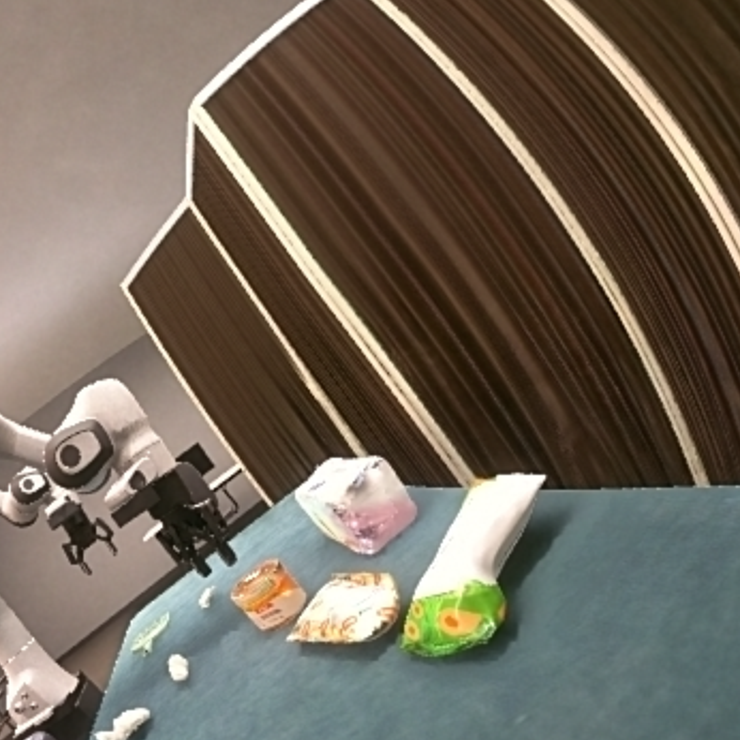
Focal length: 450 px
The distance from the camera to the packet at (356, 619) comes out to fourteen inches.
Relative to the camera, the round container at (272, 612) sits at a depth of twenty inches.
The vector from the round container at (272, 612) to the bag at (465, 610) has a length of thirteen inches.
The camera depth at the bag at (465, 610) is eleven inches.
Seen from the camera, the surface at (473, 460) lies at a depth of forty inches.
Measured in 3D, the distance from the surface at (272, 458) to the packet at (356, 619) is fifty inches.
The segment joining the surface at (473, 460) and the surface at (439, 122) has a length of thirty inches.
